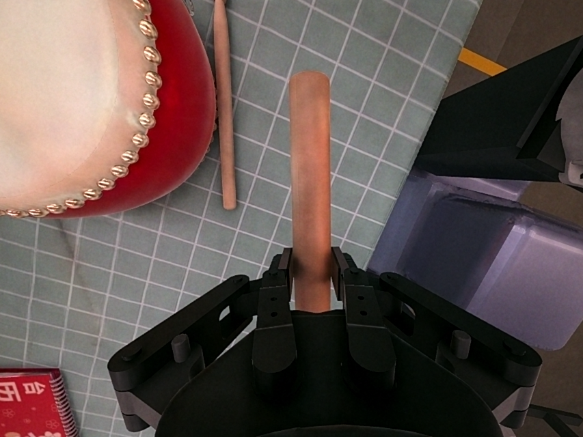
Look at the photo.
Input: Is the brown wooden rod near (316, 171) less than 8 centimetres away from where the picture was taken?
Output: No
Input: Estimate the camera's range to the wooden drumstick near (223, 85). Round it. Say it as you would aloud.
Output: Twenty-three centimetres
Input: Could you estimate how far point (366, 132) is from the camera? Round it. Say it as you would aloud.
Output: Twenty-six centimetres
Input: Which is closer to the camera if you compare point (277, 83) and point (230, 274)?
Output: Point (277, 83)
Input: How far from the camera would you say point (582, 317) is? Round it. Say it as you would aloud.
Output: Twenty-nine centimetres
